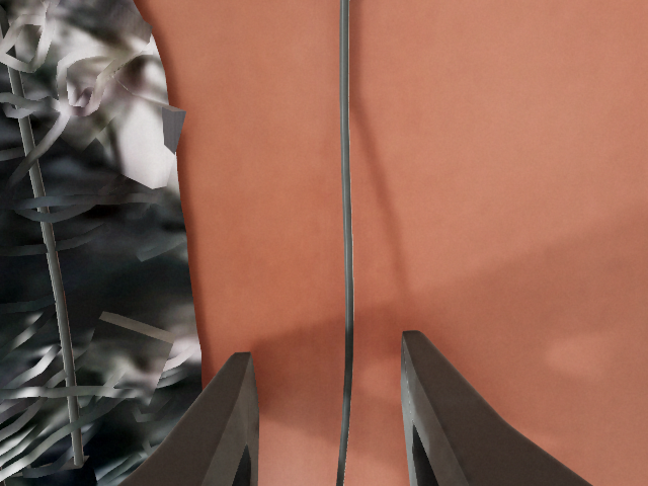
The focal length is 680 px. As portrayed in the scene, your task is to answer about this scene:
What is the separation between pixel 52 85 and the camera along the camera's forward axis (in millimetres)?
93

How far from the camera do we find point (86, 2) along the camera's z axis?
0.086 metres

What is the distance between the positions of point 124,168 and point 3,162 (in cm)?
1.6

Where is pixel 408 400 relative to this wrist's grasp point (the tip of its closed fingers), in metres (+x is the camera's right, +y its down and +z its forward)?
(0.012, 0.003, -0.010)

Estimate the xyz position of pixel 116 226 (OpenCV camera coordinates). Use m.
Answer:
(-0.031, -0.002, 0.102)

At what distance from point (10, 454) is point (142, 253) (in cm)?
3.5

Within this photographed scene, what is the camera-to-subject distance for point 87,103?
9.5cm

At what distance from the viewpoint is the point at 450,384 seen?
0.285 ft

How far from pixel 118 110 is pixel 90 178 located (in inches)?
0.44

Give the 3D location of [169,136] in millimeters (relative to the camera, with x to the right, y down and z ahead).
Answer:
(-21, -15, 95)

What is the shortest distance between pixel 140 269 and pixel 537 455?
63 millimetres

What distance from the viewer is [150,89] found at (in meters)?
0.096

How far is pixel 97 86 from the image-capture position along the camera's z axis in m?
0.091

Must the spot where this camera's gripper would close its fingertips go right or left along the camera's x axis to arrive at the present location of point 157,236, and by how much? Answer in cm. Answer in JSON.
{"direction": "left", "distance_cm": 2.6}

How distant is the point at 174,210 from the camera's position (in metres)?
0.102

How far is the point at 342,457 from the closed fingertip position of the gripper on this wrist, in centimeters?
1.4

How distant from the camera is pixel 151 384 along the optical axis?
0.344ft

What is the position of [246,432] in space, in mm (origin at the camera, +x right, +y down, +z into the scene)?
(-11, 28, 100)

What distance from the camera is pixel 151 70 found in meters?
0.094
